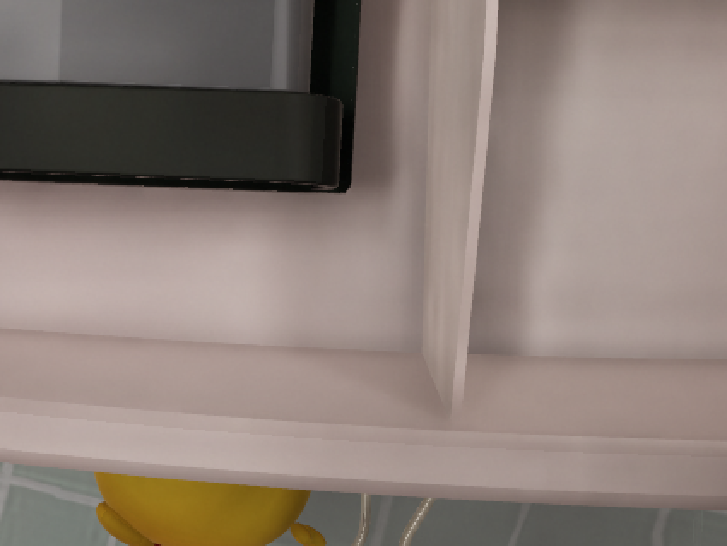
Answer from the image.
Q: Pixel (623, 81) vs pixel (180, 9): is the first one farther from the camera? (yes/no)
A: Yes
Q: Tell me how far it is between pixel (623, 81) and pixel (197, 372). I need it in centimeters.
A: 5.9
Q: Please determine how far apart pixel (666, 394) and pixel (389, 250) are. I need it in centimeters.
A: 3.4
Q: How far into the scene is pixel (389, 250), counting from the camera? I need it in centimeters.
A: 12.7
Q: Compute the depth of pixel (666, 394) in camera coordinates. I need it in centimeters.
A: 11.8
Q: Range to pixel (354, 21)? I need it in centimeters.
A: 11.3
